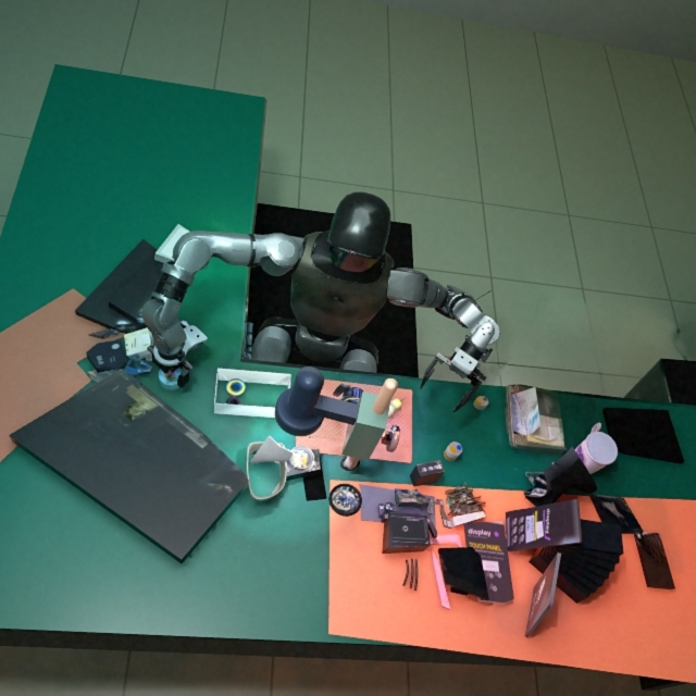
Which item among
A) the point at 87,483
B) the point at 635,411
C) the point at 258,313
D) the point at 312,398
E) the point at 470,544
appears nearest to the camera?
the point at 312,398

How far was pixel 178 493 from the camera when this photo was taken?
4.966ft

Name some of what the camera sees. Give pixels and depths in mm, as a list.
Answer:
- dark rectangular slab (647, 547): 1683 mm
- black slab (464, 574): 1522 mm
- rectangular box (544, 439): 1755 mm
- black flat panel (625, 422): 1849 mm

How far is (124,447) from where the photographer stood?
5.050 feet

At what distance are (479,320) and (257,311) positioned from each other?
4.223ft

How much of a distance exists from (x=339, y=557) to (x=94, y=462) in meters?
0.542

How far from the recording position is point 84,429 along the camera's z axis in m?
1.543

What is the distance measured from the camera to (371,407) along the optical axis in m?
1.407

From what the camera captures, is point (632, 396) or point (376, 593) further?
point (632, 396)

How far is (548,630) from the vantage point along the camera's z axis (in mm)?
1557

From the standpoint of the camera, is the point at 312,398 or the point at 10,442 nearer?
the point at 312,398

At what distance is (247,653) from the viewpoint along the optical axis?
185.3cm

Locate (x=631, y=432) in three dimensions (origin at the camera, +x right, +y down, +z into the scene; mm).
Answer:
(702, 209, 1838)

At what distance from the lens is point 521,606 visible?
1.571m

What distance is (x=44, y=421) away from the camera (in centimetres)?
153.5

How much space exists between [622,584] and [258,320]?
154.0 cm

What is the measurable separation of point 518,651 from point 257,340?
0.938 meters

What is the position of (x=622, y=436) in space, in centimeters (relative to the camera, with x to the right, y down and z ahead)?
(67.6, 21.8, 182.6)
